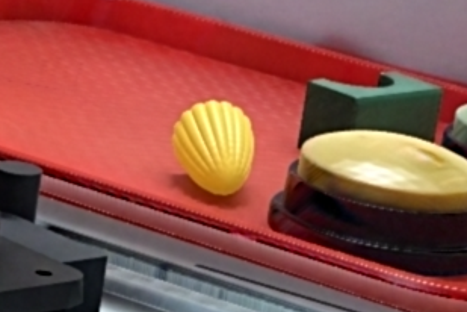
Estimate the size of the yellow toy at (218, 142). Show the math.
Actual size ≈ 3.3 cm
Edges: (188, 174), (245, 116)
Size in the image = √((245 − 188)² + (174 − 116)²) = 81 px
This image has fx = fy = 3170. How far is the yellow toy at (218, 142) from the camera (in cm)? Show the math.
Distance from the camera = focal length × actual size / size in the image = 3170 × 3.3 / 81 = 129.1 cm
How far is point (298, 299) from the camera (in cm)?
116.2
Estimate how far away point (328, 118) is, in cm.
133.7
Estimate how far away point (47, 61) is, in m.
1.444
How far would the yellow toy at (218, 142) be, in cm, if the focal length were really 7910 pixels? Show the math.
Distance from the camera = focal length × actual size / size in the image = 7910 × 3.3 / 81 = 322.3 cm
